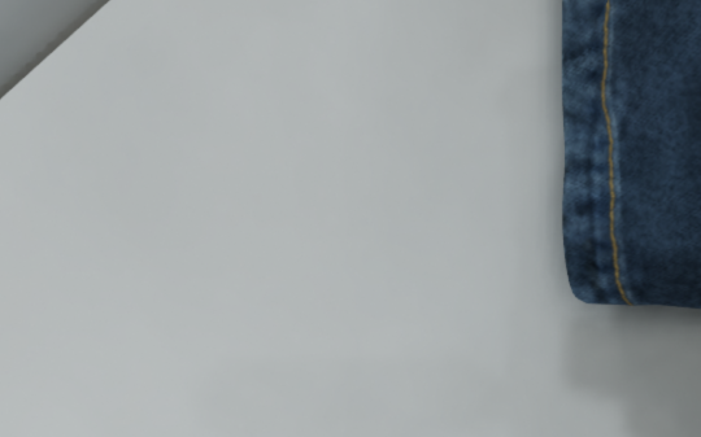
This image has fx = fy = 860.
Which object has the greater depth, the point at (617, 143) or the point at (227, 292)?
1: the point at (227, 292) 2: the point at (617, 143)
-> 1
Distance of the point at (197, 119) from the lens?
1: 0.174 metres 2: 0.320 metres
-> 2
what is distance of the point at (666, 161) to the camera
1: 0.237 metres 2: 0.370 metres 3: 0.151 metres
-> 1
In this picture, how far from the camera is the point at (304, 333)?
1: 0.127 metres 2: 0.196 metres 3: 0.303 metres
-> 3
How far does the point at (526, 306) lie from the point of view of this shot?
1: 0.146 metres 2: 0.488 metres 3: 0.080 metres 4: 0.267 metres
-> 4
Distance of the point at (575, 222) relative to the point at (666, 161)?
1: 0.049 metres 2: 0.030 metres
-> 2
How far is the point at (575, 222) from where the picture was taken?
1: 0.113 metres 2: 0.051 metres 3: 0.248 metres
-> 3
